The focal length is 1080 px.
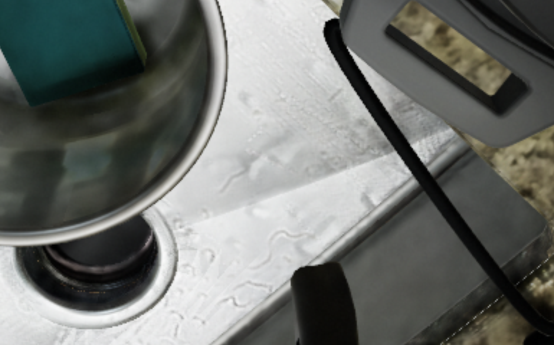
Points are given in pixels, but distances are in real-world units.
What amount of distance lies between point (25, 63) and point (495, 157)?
269 millimetres

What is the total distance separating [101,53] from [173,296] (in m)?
0.196

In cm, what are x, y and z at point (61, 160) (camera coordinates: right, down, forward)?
(-11.8, -0.7, 59.9)

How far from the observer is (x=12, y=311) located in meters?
0.734

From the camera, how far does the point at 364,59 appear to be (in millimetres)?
277

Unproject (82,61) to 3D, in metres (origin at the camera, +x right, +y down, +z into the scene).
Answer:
(-0.108, -0.062, 0.610)

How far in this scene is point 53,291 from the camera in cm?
74.2

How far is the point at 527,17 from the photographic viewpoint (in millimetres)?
238

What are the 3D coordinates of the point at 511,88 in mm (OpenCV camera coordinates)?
(63, -23, 289)

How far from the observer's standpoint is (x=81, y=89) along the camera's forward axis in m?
0.619

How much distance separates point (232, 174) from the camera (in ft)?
2.257

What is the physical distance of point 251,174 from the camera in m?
0.688

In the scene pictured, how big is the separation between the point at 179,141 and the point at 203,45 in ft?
0.267

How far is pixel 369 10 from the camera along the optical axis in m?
0.270

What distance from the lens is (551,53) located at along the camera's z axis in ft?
0.913

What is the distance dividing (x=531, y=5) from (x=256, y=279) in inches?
19.87

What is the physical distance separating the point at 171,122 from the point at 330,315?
0.428m

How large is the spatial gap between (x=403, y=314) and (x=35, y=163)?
22.0 centimetres
